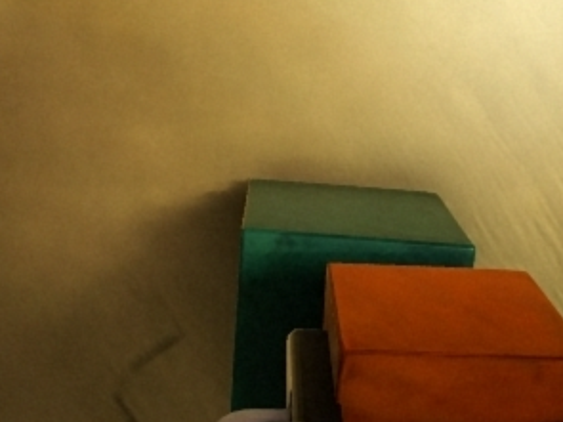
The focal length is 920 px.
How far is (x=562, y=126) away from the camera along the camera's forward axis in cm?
23.7

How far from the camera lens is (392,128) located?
0.779 ft

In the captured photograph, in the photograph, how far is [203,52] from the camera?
0.233m

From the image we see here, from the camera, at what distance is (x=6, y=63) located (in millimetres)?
235

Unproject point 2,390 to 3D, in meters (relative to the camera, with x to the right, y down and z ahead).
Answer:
(-0.077, 0.050, 0.258)

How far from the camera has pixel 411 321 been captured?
147 mm

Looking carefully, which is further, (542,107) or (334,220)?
(542,107)

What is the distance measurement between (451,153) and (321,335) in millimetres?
94

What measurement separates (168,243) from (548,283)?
10.3 cm

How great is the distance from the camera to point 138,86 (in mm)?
236

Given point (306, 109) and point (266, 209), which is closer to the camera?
point (266, 209)

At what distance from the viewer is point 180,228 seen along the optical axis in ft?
0.804

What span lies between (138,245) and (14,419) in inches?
2.47

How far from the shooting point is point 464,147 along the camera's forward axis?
239mm

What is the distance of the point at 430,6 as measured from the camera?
0.753 feet

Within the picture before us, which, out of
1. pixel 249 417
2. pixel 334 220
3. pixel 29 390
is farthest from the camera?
pixel 29 390

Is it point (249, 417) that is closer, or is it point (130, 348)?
point (249, 417)

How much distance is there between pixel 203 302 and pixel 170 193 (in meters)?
0.031

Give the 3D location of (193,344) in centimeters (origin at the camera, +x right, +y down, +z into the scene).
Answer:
(-2.4, 3.7, 25.3)

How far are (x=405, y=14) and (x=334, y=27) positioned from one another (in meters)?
0.018

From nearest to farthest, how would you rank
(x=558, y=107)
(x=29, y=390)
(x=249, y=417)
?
(x=249, y=417) < (x=558, y=107) < (x=29, y=390)

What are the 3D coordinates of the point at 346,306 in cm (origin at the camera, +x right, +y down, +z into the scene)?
(1.1, 1.6, 15.2)

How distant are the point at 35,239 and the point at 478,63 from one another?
0.411ft
